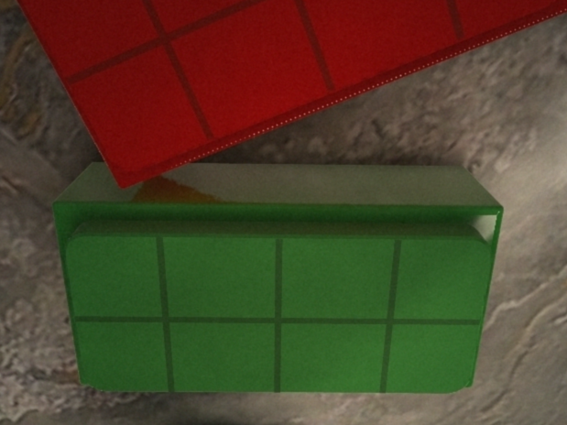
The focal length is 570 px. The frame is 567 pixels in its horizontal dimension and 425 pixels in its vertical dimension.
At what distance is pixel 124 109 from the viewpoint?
0.226 feet

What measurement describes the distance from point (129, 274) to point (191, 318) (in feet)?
0.035

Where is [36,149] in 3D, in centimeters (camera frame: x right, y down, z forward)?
(-4.2, -1.1, 9.6)

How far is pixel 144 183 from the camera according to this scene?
0.086 meters

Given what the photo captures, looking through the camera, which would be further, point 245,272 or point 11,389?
point 11,389

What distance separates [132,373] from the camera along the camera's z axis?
8.4 centimetres

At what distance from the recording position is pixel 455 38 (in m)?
0.066

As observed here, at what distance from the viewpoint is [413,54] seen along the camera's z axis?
6.7cm

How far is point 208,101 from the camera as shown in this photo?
0.069 metres

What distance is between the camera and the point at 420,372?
8.4 cm

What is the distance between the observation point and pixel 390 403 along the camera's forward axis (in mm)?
118

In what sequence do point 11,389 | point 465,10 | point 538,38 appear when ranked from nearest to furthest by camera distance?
point 465,10, point 538,38, point 11,389

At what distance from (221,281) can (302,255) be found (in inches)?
0.47

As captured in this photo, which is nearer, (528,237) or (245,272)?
(245,272)

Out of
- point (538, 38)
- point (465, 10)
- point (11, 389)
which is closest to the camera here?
point (465, 10)

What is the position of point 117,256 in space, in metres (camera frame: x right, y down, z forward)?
(-0.022, 0.006, 0.077)

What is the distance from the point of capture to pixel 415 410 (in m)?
0.118

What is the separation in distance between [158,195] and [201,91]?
0.065 feet

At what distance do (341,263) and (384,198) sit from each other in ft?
0.040

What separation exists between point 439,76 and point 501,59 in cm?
1.0

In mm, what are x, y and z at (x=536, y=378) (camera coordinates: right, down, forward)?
(52, 34, 115)

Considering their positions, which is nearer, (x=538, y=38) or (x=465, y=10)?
(x=465, y=10)

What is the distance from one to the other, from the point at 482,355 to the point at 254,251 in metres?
0.062
